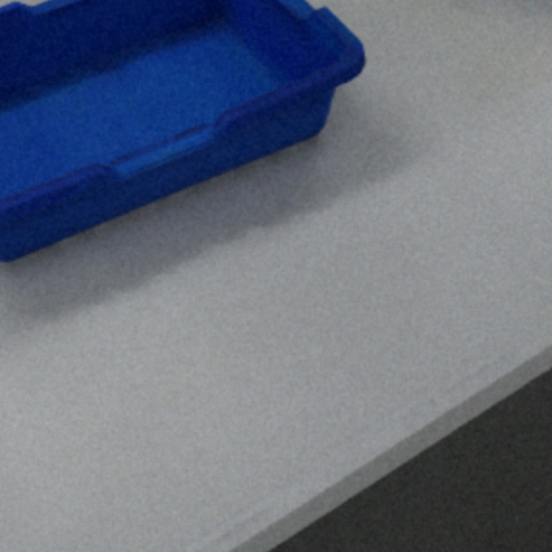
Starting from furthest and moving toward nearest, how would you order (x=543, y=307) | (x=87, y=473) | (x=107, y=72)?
1. (x=107, y=72)
2. (x=543, y=307)
3. (x=87, y=473)

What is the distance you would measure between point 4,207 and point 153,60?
0.257m

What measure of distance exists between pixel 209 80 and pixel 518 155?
0.247 meters

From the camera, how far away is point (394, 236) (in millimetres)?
495

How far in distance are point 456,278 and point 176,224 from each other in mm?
188

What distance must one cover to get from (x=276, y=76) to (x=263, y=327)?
0.238 metres

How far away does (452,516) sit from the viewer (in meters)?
1.151

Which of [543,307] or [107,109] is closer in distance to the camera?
[543,307]

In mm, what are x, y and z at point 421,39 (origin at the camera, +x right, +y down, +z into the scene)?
(122, -203, 613)

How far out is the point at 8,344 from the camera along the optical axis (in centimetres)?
45.4

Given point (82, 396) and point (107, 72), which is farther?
point (107, 72)

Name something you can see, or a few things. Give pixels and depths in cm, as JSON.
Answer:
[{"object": "blue bin", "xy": [174, 85], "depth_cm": 59.3}]

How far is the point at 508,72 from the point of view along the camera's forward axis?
22.94 inches

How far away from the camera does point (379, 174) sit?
52.7cm

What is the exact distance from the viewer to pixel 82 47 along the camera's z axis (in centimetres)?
60.3

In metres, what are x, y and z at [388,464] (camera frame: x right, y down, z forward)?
(0.059, 0.102, 0.431)

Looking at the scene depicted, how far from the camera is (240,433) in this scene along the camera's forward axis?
41.9 cm

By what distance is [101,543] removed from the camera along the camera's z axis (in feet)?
1.266
